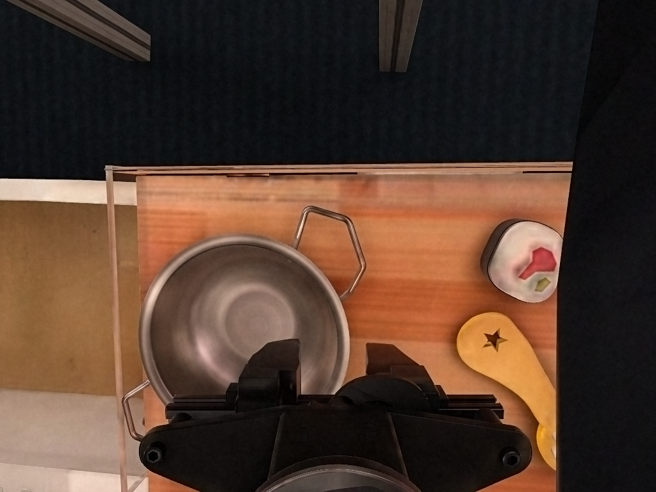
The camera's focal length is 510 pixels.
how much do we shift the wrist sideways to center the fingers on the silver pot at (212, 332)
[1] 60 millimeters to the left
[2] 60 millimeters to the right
[1]

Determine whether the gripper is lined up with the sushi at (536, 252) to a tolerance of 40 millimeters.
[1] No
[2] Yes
[1]

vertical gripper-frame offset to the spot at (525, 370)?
15 millimeters down

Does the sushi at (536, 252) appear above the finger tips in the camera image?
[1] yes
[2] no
[1]

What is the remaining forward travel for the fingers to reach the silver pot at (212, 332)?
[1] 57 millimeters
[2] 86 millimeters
[1]

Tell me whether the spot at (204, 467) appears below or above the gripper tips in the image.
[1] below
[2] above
[1]

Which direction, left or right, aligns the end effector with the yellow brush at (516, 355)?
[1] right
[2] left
[1]

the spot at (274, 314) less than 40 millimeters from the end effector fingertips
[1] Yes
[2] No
[2]

